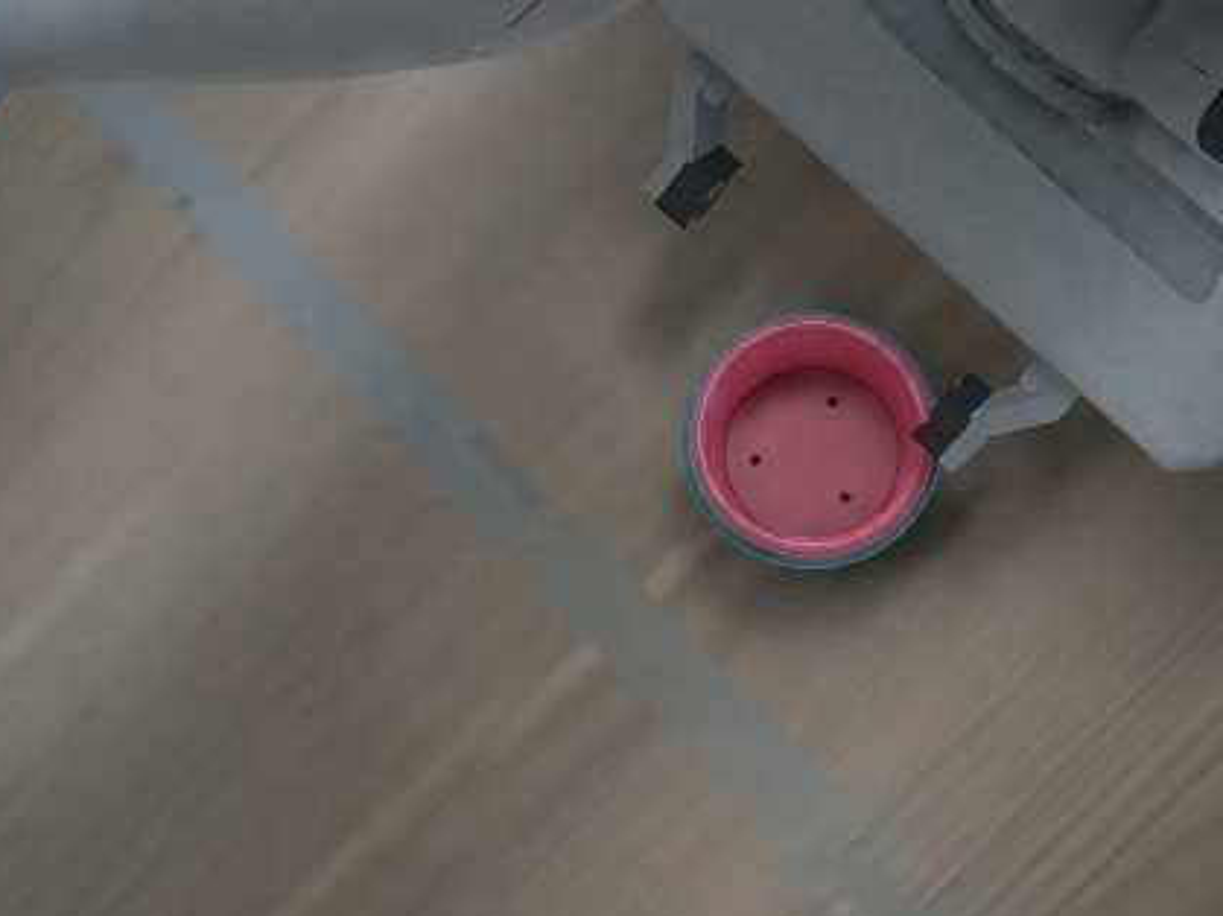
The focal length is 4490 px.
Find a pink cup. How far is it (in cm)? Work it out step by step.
Location: (842, 468)
Opposite edges: (811, 315), (811, 557)
Apparent size = 557 - 315 = 242 px
Real size ≈ 6.2 cm
Distance from the camera = focal length × real size / apparent size = 4490 × 6.2 / 242 = 115.0 cm
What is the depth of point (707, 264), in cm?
119.7
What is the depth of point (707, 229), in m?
1.198
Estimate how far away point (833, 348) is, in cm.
116.3
